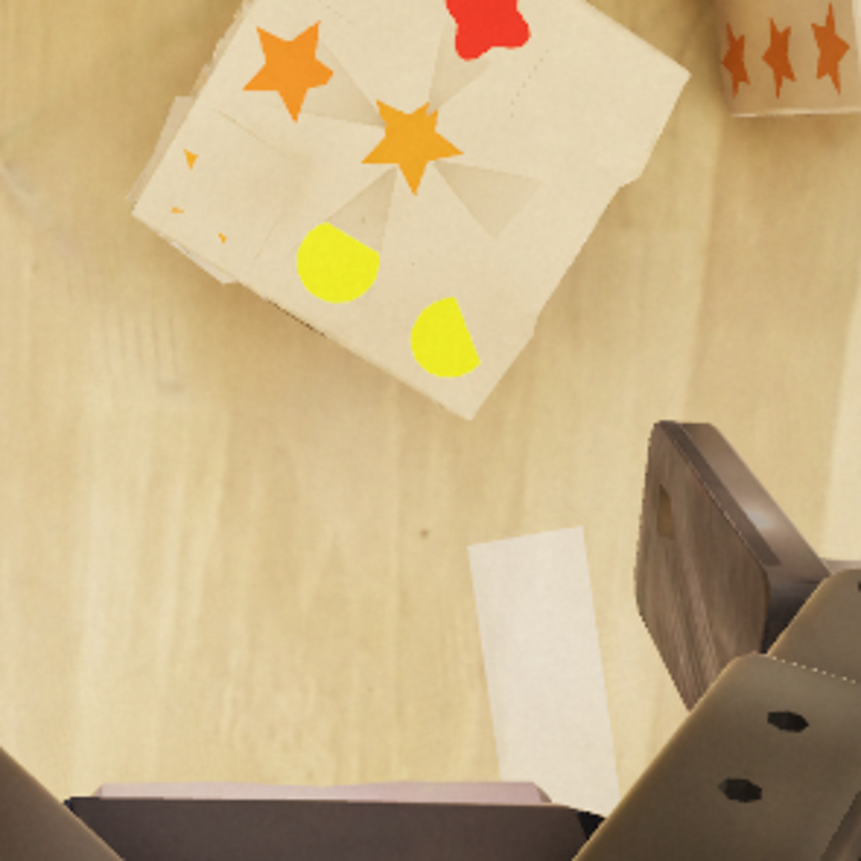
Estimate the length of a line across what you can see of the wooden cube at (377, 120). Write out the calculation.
Actual span ≈ 5.6 cm
Endpoints: (232, 23), (575, 253)
Apparent span = √((575 - 232)² + (253 - 23)²) = 413 px
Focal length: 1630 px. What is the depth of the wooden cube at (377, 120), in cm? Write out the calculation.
Distance = focal length · actual span / apparent span = 1630 · 5.6 / 413 = 22.1 cm
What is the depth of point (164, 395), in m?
0.280
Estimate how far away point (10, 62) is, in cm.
27.1
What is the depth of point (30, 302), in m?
0.277
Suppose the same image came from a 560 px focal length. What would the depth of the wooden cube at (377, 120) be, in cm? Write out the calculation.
Distance = focal length · actual span / apparent span = 560 · 5.6 / 413 = 7.6 cm
